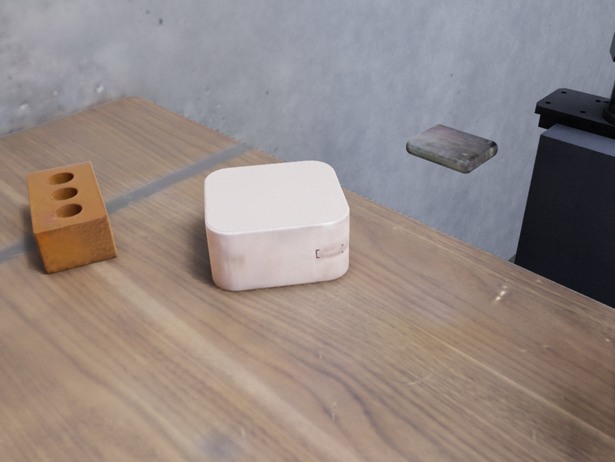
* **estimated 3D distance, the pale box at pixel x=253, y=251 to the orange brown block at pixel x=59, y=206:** 17cm
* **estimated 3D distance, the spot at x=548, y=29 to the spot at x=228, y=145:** 118cm
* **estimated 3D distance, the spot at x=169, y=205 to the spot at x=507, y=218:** 141cm
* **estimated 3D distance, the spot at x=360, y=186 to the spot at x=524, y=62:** 61cm
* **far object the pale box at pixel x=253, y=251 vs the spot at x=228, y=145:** the spot at x=228, y=145
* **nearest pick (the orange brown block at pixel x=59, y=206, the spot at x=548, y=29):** the orange brown block at pixel x=59, y=206
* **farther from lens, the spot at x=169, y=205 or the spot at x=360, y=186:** the spot at x=360, y=186
